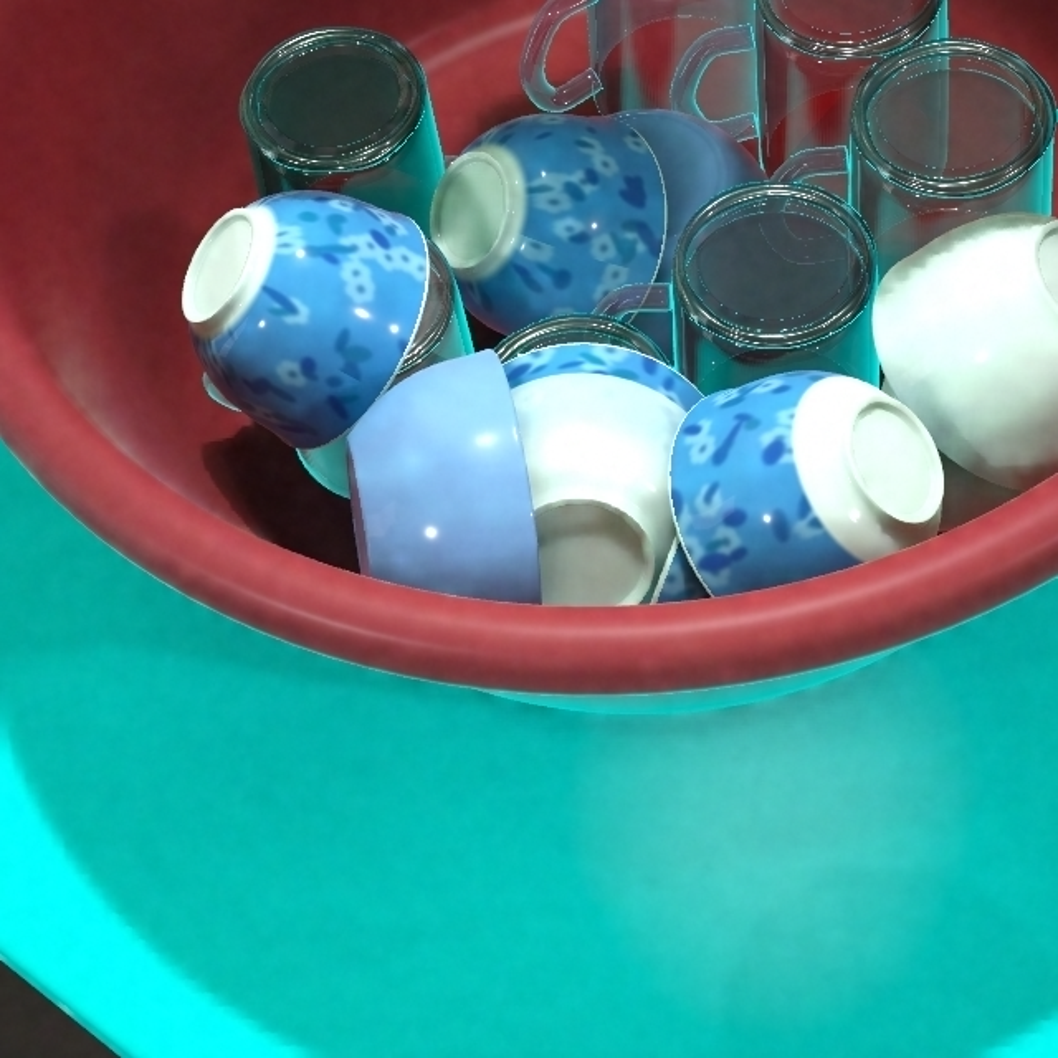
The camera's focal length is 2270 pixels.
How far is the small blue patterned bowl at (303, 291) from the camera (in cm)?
68.8
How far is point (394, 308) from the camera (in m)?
0.68
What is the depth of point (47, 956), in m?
0.68
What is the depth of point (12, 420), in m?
0.59
